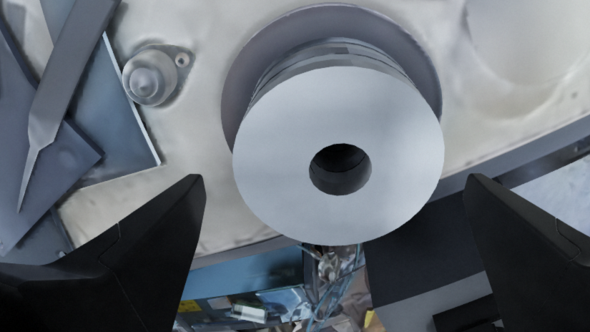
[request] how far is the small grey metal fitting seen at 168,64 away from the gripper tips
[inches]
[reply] Roughly 3.6 in.
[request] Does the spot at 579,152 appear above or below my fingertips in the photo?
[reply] Above.
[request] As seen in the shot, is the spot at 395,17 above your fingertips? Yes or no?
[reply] Yes.
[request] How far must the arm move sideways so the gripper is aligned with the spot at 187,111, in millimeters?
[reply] 69 mm to the left.
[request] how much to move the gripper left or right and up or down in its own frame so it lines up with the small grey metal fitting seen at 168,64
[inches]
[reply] 2.8 in to the left, 1.1 in up.
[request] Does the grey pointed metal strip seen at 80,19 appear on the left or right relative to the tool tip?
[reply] Left.
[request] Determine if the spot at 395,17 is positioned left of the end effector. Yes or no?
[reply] No.
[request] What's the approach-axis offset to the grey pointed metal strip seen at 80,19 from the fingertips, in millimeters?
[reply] Roughly 48 mm.
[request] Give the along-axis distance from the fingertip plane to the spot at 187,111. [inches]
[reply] Roughly 2.3 in.
